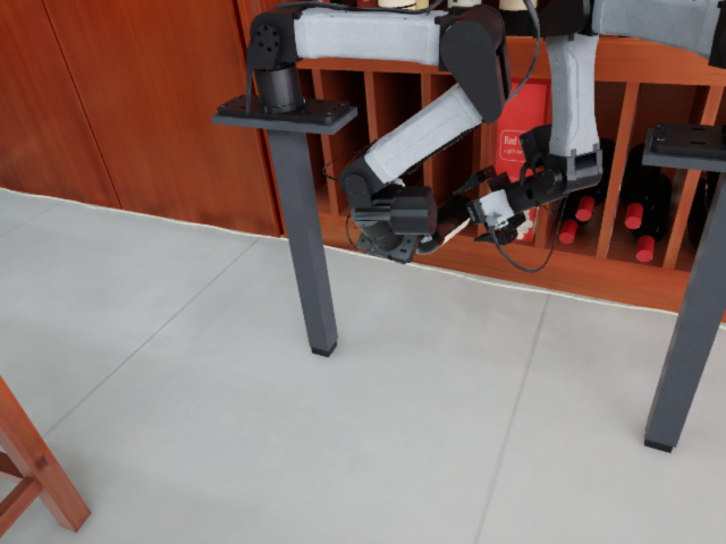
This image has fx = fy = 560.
In this image, is the wooden chair @ 70,510 over 400 mm away from the camera? Reply YES or NO.
YES
Distance of the spot at 69,508 from the lens?
821 mm
how far away is the spot at 461,107 from the camera in this shot
715 mm
distance the spot at 723,128 and the wooden chair @ 70,510
988 mm
